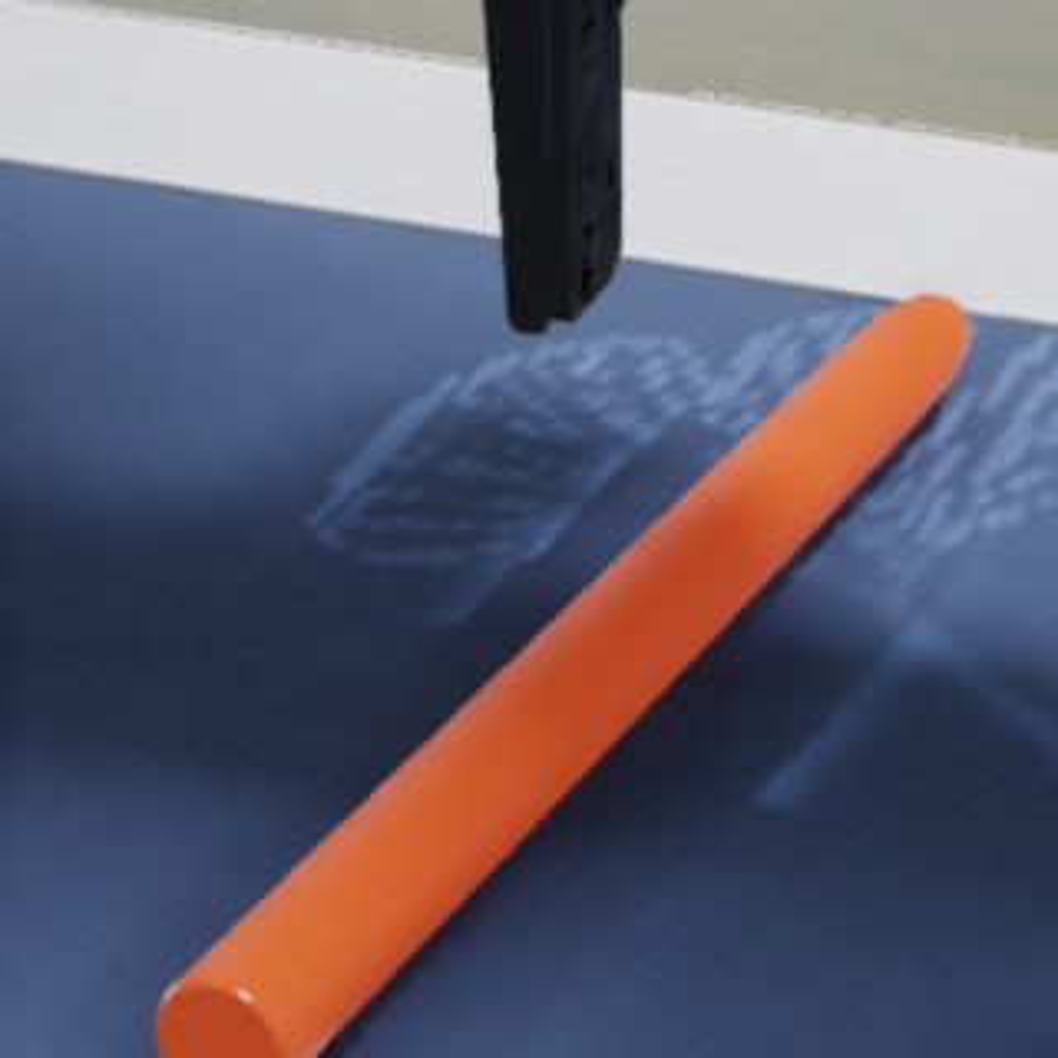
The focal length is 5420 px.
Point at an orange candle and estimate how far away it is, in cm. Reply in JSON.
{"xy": [775, 504], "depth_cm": 50.0}
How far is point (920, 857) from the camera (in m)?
0.460
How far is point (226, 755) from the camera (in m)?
0.470
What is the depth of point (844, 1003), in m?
0.437
